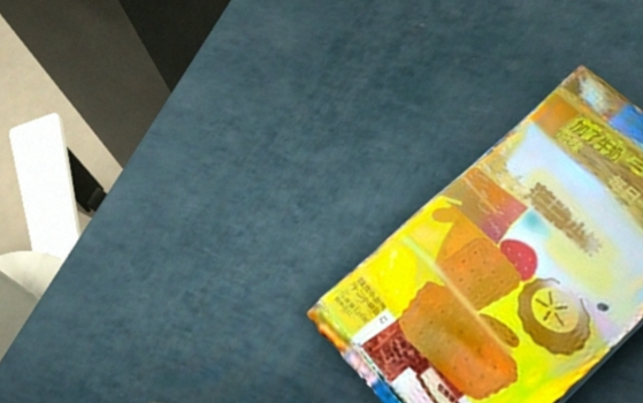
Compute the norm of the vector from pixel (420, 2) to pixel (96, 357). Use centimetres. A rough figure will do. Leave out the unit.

22

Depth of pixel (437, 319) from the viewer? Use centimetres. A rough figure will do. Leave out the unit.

29

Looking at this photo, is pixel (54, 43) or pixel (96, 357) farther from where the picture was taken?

pixel (54, 43)

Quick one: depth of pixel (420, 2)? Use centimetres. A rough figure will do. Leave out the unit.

39

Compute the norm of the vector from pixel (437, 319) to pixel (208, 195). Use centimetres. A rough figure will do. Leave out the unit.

12

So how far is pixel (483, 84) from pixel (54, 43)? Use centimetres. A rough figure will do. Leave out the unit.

34

